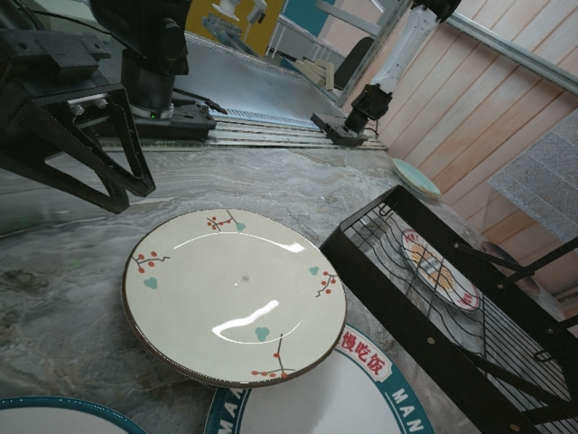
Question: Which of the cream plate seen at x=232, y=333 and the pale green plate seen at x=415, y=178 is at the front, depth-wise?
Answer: the cream plate

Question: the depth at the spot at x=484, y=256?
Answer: approximately 43.4 cm

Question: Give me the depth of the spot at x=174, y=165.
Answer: approximately 33.6 cm

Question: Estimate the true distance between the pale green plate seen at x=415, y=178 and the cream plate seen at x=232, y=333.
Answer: approximately 86.5 cm

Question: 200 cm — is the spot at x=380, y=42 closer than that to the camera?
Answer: yes

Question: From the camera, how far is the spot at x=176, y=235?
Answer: approximately 24.7 cm

